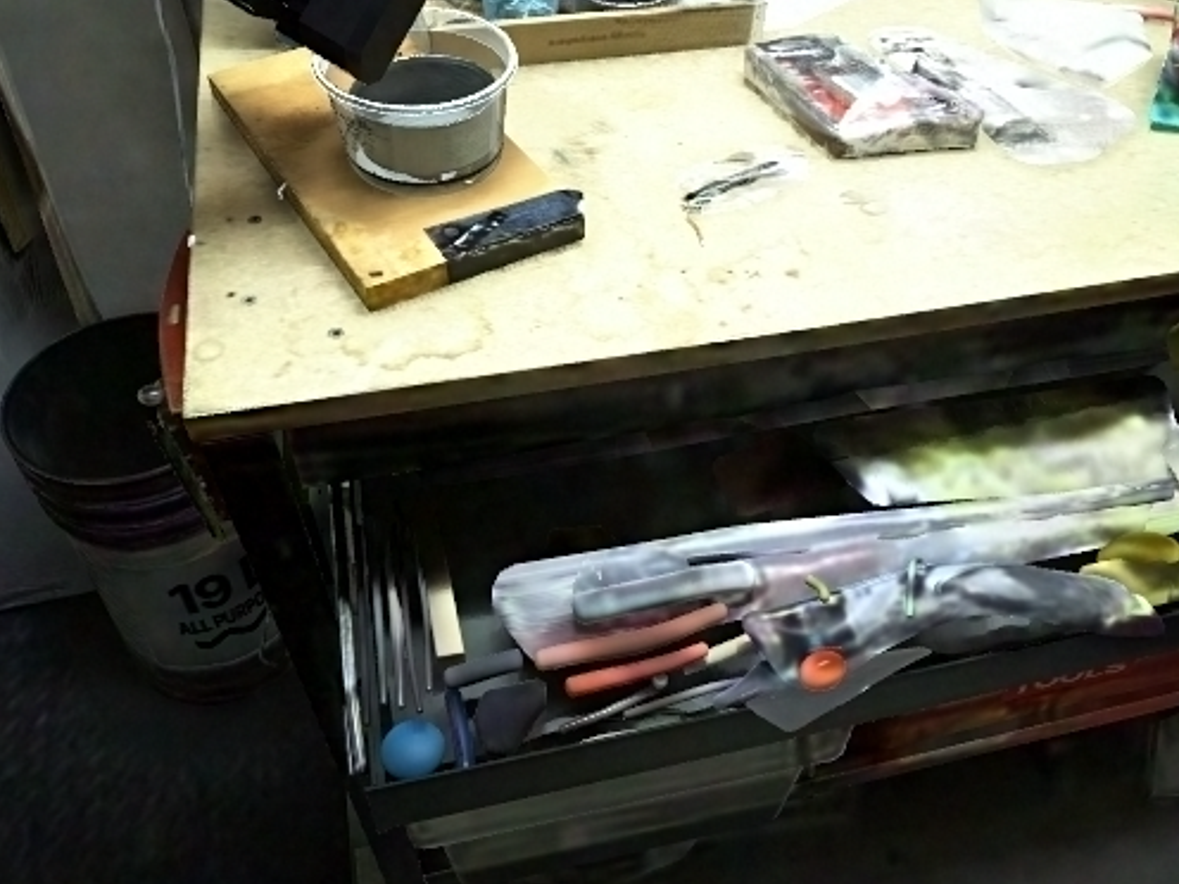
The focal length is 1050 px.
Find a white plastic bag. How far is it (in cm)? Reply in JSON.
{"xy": [1118, 51], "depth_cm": 71.4}
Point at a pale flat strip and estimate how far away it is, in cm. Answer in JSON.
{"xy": [438, 607], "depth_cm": 65.0}
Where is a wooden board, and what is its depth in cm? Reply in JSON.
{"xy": [483, 217], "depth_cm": 61.3}
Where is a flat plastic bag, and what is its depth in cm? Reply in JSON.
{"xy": [1037, 110], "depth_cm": 73.9}
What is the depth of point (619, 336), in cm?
58.0
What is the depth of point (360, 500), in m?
0.753
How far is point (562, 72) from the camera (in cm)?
77.0
